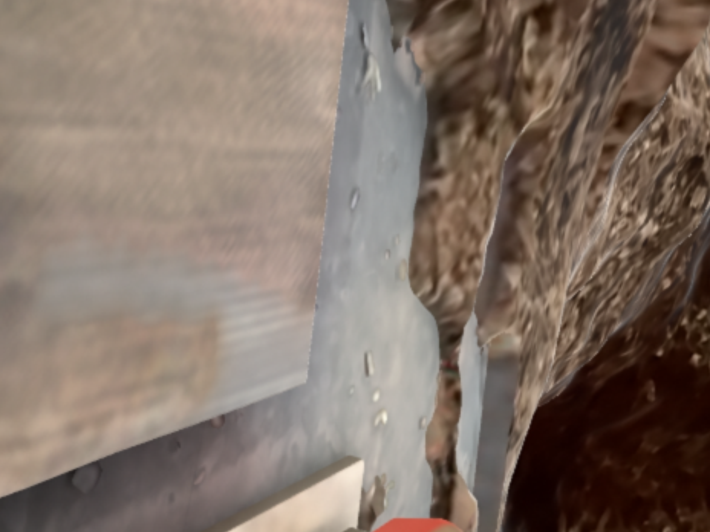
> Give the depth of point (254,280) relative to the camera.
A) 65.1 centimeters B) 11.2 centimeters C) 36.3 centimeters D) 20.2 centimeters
D
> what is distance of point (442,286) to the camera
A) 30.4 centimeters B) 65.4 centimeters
A
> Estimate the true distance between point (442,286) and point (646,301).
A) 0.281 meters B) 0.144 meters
A
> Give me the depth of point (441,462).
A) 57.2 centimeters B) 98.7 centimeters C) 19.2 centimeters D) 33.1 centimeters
D
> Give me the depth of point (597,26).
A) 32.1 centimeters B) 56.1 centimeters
A
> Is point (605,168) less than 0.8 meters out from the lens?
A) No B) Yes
B
